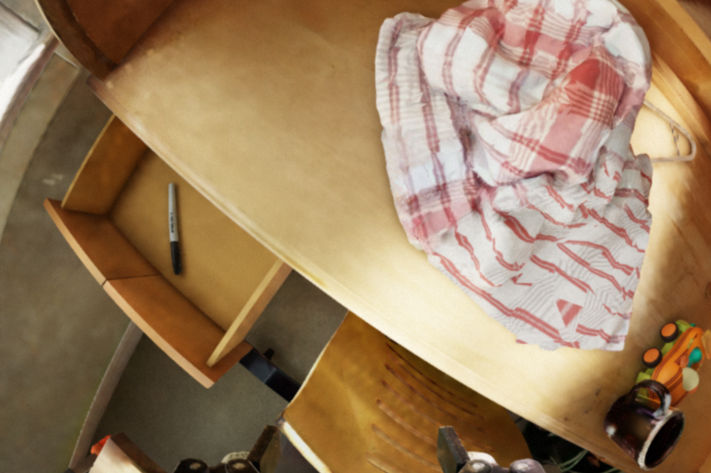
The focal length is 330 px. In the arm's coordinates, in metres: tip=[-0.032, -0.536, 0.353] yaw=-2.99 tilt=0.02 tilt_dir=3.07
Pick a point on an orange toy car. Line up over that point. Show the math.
Orange toy car: pixel (682, 336)
Where the gripper would land: (356, 317)
Error right in the picture ~ 0.397 m
Error up in the picture ~ -0.018 m
Picture right, in the arm's axes = (cos(yaw), sin(yaw)) = (cos(-2.99), sin(-2.99)) = (-0.989, -0.151)
Picture up, in the arm's axes = (-sin(yaw), cos(yaw)) = (0.151, -0.989)
Move = error right * picture right + error up * picture up = 0.397 * (-0.989, -0.151) + (-0.018) * (0.151, -0.989) = (-0.395, -0.042) m
Target = tip + move = (-0.032, -0.536) + (-0.395, -0.042) = (-0.427, -0.578) m
Distance to move = sqrt((-0.395)**2 + (-0.042)**2) = 0.397 m
Already lined up (within 0.02 m)? 0.397 >= 0.02, so no
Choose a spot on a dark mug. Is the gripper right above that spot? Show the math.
Dark mug: pixel (626, 420)
Where the gripper would land: (356, 317)
Error right in the picture ~ 0.295 m
Error up in the picture ~ -0.097 m
Picture right, in the arm's axes = (cos(yaw), sin(yaw)) = (cos(-2.99), sin(-2.99)) = (-0.989, -0.151)
Picture up, in the arm's axes = (-sin(yaw), cos(yaw)) = (0.151, -0.989)
Move = error right * picture right + error up * picture up = 0.295 * (-0.989, -0.151) + (-0.097) * (0.151, -0.989) = (-0.306, 0.051) m
Target = tip + move = (-0.032, -0.536) + (-0.306, 0.051) = (-0.338, -0.485) m
Distance to move = sqrt((-0.306)**2 + 0.051**2) = 0.310 m
Lined up (within 0.02 m)? 0.310 >= 0.02, so no
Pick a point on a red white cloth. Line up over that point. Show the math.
Red white cloth: pixel (562, 243)
Where the gripper would land: (356, 317)
Error right in the picture ~ 0.191 m
Error up in the picture ~ 0.106 m
Picture right, in the arm's axes = (cos(yaw), sin(yaw)) = (cos(-2.99), sin(-2.99)) = (-0.989, -0.151)
Picture up, in the arm's axes = (-sin(yaw), cos(yaw)) = (0.151, -0.989)
Move = error right * picture right + error up * picture up = 0.191 * (-0.989, -0.151) + 0.106 * (0.151, -0.989) = (-0.173, -0.134) m
Target = tip + move = (-0.032, -0.536) + (-0.173, -0.134) = (-0.205, -0.670) m
Distance to move = sqrt((-0.173)**2 + (-0.134)**2) = 0.219 m
Already lined up (within 0.02 m)? 0.219 >= 0.02, so no
